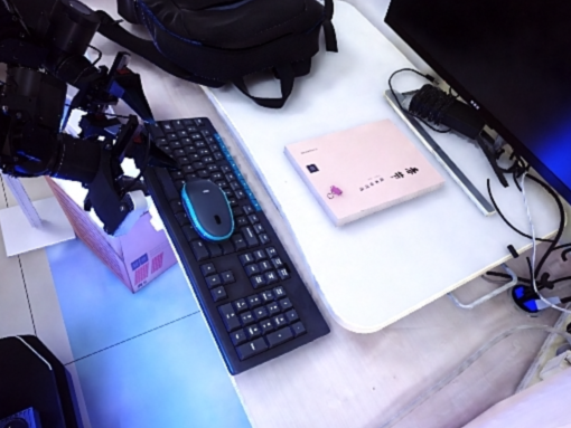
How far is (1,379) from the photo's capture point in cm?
104.0

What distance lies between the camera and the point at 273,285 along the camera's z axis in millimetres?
577

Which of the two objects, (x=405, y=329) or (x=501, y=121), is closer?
(x=405, y=329)

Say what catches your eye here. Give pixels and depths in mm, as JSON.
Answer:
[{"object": "black power adapter", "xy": [438, 111], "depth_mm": 758}, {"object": "pink book", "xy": [389, 167], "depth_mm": 671}, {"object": "black backpack", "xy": [242, 37], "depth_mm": 765}]

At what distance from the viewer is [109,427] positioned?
3.703ft

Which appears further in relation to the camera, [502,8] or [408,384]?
[502,8]

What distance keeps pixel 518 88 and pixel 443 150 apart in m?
0.165

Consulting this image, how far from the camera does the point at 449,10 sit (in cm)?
68.3

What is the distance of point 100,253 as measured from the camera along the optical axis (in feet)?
4.462

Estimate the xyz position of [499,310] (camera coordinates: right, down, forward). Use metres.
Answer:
(0.329, 0.148, 0.627)

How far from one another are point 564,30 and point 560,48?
0.021 metres

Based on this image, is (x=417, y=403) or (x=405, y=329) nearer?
(x=417, y=403)

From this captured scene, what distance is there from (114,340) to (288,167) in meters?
0.903

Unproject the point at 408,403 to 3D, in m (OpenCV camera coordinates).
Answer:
(0.157, 0.242, 0.525)

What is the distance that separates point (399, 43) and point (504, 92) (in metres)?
0.378

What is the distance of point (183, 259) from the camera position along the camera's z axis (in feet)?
1.880

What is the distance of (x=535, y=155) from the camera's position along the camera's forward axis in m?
0.607

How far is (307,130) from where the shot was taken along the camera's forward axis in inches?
28.64
